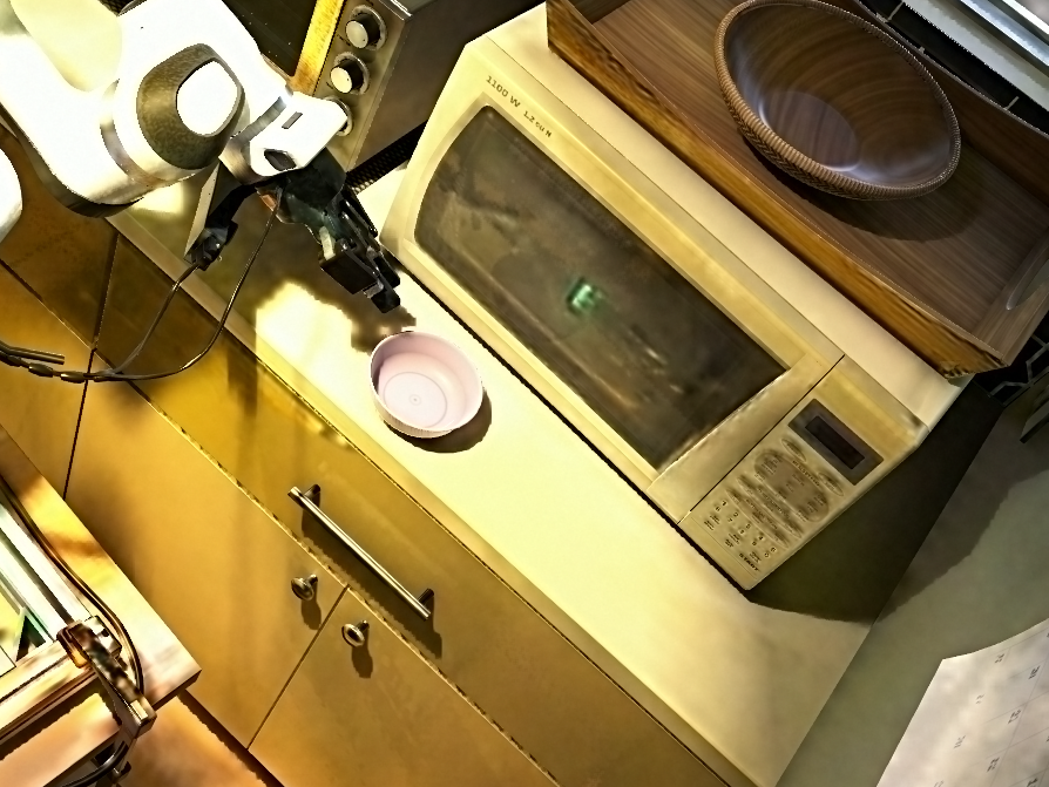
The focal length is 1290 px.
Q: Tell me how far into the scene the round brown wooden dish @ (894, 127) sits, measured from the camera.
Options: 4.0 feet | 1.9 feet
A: 4.0 feet
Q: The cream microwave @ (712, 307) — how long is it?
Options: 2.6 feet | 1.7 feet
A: 1.7 feet
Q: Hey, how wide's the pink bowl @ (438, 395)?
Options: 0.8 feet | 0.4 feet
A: 0.4 feet
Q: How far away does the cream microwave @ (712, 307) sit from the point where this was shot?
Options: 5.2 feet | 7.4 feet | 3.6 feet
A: 3.6 feet
